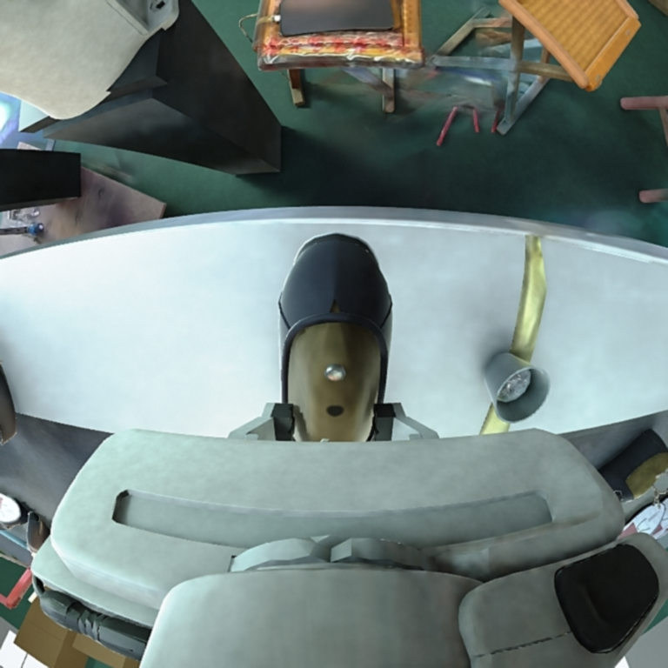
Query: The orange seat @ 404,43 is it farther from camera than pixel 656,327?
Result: yes
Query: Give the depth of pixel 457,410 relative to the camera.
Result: Close to 294 millimetres.
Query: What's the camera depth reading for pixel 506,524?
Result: Somewhere near 78 millimetres.
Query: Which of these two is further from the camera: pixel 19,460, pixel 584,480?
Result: Pixel 19,460.
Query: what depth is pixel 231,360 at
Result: About 273 millimetres from the camera.
